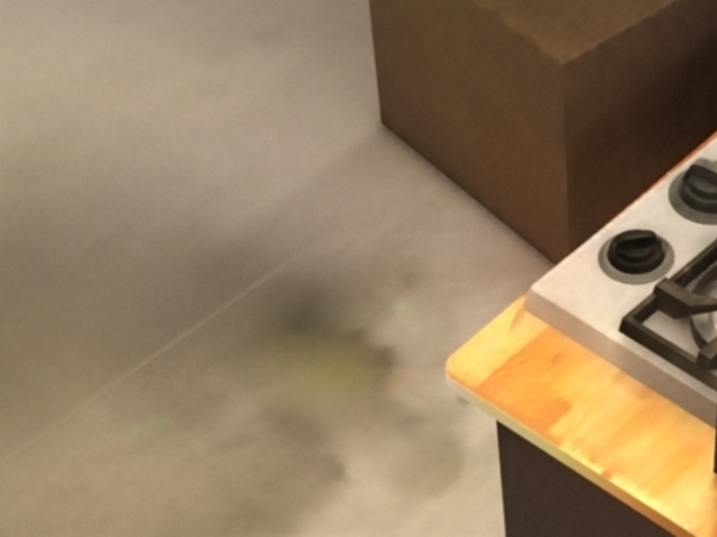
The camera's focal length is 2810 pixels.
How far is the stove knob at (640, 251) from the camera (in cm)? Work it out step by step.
Real size: about 3.8 cm
Endpoints: (607, 251), (665, 251)
Size in the image = 665 - 607 = 58 px
Depth = focal length * real size / size in the image = 2810 * 3.8 / 58 = 184.1 cm
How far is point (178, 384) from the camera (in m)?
2.566
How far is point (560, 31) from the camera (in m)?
2.517
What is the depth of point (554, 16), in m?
2.533
